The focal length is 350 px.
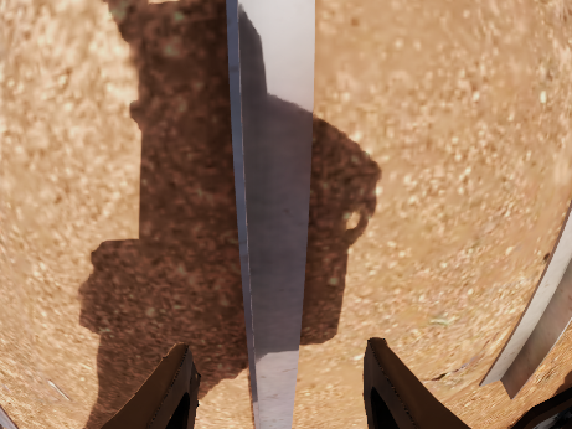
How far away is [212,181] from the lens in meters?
0.112

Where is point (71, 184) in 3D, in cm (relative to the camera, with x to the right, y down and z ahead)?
(-7.6, -1.1, 10.5)

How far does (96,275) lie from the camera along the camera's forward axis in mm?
127

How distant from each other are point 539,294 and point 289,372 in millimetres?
156

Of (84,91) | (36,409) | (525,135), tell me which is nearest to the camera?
(84,91)

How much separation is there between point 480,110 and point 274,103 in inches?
2.98

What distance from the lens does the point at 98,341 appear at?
0.485 ft

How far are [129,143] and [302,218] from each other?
64mm

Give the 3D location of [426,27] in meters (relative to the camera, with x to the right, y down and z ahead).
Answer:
(0.045, -0.059, 0.093)

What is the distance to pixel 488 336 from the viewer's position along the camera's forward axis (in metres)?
0.185

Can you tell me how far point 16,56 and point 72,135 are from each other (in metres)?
0.035

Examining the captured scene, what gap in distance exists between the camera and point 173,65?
9.1 cm

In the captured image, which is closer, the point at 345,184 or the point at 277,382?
the point at 345,184

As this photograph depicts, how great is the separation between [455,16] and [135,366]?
0.211 metres

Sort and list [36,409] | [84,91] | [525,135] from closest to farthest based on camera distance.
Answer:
1. [84,91]
2. [525,135]
3. [36,409]

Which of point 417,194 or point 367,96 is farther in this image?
point 417,194

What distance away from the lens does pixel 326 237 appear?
129 mm

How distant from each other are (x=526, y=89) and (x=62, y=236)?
0.190 m

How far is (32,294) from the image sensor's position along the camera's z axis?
12.9cm

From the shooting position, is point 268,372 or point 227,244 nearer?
point 227,244

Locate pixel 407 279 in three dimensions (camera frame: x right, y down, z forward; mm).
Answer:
(55, 29, 146)

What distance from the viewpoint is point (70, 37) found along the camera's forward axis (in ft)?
0.265

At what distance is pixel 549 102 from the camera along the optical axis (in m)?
0.109
